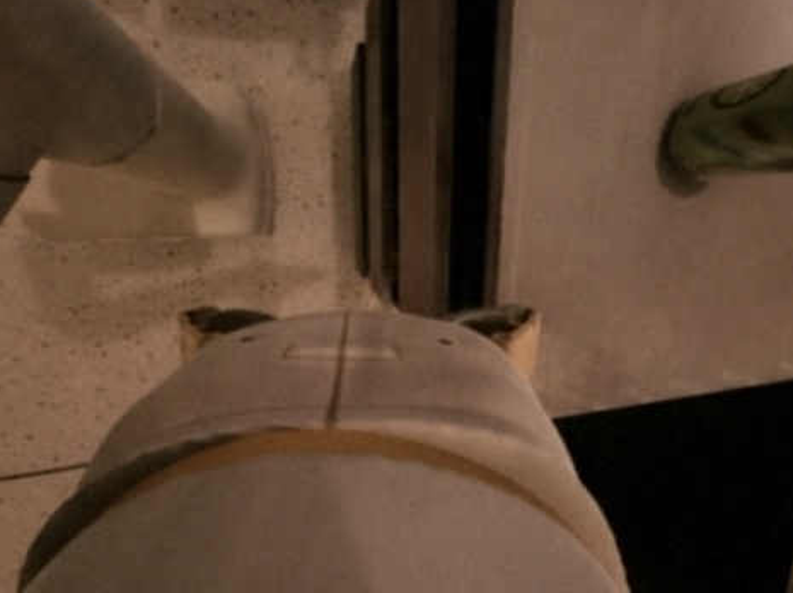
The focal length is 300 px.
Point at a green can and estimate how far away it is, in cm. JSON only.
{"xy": [764, 145], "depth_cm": 18.0}
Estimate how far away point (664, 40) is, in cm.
21.7
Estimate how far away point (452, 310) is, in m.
0.43
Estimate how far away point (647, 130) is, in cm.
22.6
